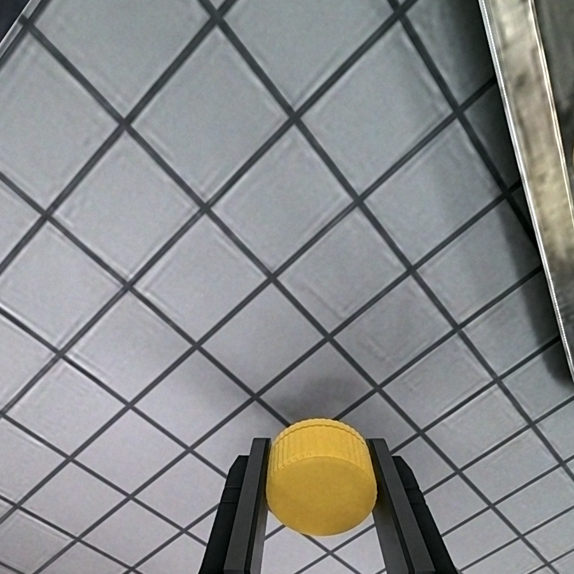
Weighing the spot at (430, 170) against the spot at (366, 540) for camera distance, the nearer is the spot at (430, 170).
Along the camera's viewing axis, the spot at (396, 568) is seven centimetres out.
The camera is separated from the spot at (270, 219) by nine centimetres.
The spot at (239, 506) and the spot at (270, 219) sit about nine centimetres from each other.
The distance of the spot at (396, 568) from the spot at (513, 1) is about sixteen centimetres.
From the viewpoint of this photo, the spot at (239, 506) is seven centimetres away.
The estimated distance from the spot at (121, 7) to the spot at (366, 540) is twenty-eight centimetres.
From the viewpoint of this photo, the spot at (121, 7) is seven centimetres away.
